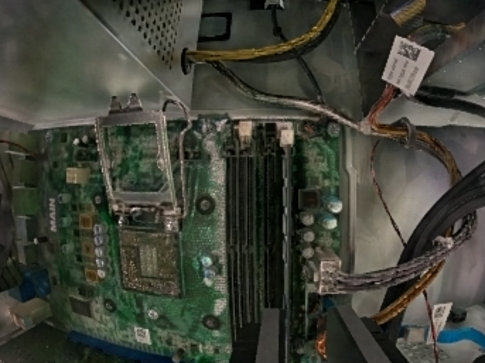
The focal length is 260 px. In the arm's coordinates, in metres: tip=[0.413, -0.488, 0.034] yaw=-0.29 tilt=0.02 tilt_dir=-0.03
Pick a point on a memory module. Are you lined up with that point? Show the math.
Memory module: at (289, 280)
Going straight down, the gripper lands at: (290, 273)
Gap right in the image ≈ -0.003 m
Gap up in the image ≈ 0.007 m (measured parallel to the ground, though from here the point appears below the landing spot)
Image right, in the arm's axes = (cos(yaw), sin(yaw)) = (cos(-0.29), sin(-0.29)) = (0.958, -0.286)
Image up, in the arm's axes = (-sin(yaw), cos(yaw)) = (0.286, 0.958)
Move = gap right × image right + gap up × image up = -0.003 × (0.958, -0.286) + 0.007 × (0.286, 0.958) = (-0.001, 0.008) m
New position = tip + move = (0.413, -0.488) + (-0.001, 0.008) = (0.412, -0.480) m
Length of the move = √((-0.001)² + 0.008²) = 0.008 m
Lined up (within 0.02 m)? 0.008 < 0.02, so yes
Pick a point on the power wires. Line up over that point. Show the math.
Power wires: at (447, 247)
Going straight down, the gripper lands at: (290, 273)
Gap right in the image ≈ 0.062 m
Gap up in the image ≈ 0.024 m
Image right, in the arm's axes = (cos(yaw), sin(yaw)) = (cos(-0.29), sin(-0.29)) = (0.958, -0.286)
Image up, in the arm's axes = (-sin(yaw), cos(yaw)) = (0.286, 0.958)
Move = gap right × image right + gap up × image up = 0.062 × (0.958, -0.286) + 0.024 × (0.286, 0.958) = (0.066, 0.005) m
New position = tip + move = (0.413, -0.488) + (0.066, 0.005) = (0.479, -0.483) m
Length of the move = √(0.066² + 0.005²) = 0.066 m
Lined up before moving (within 0.02 m)? 0.066 ≥ 0.02, so no
